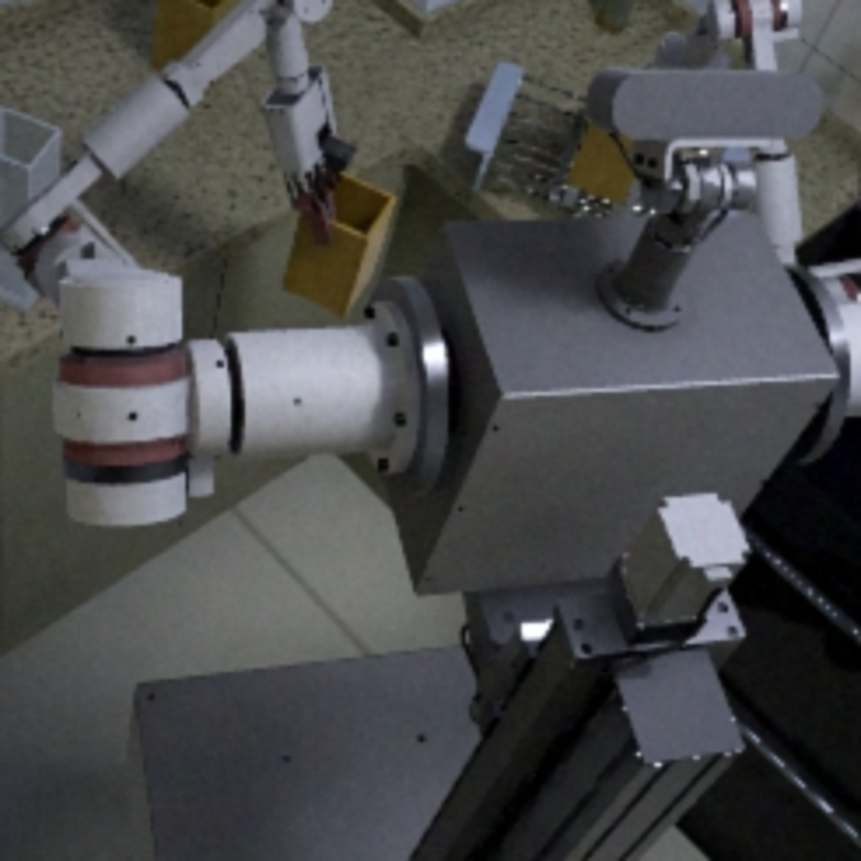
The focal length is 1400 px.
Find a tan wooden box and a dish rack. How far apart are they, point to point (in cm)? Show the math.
Tan wooden box: at (365, 208), depth: about 166.6 cm
Dish rack: at (477, 138), depth: about 189.6 cm
Offset in the image plane: about 19.0 cm
Depth offset = 189.6 - 166.6 = 23.0 cm
Straight-line distance = sqrt(offset in the image plane^2 + depth offset^2) = sqrt(19.0^2 + 23.0^2) = 29.8 cm
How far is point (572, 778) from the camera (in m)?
1.096
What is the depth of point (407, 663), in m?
1.963
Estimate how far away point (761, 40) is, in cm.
151.2
